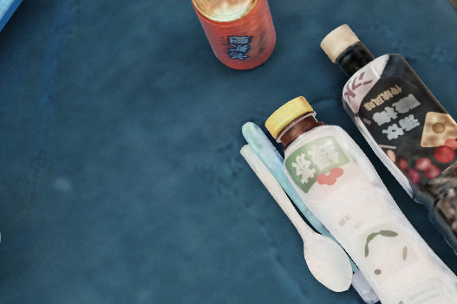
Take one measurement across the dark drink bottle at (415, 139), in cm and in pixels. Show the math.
Actual size ≈ 6.8 cm
Endpoints: (385, 164), (449, 113)
Apparent size = √((449 - 385)² + (164 - 113)²) = 82 px
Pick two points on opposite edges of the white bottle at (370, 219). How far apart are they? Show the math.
Actual size ≈ 5.5 cm
Endpoints: (339, 242), (395, 201)
Apparent size = √((395 - 339)² + (242 - 201)²) = 69 px
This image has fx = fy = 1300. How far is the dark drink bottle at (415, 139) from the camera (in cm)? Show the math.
Distance = focal length · actual size / apparent size = 1300 · 6.8 / 82 = 107.8 cm
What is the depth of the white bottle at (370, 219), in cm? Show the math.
Distance = focal length · actual size / apparent size = 1300 · 5.5 / 69 = 103.6 cm
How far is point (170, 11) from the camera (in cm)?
113.3
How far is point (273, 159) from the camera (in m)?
1.09
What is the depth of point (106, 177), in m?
1.11
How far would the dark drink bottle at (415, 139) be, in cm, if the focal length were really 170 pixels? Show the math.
Distance = focal length · actual size / apparent size = 170 · 6.8 / 82 = 14.1 cm
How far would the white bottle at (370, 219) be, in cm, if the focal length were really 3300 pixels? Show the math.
Distance = focal length · actual size / apparent size = 3300 · 5.5 / 69 = 263.0 cm
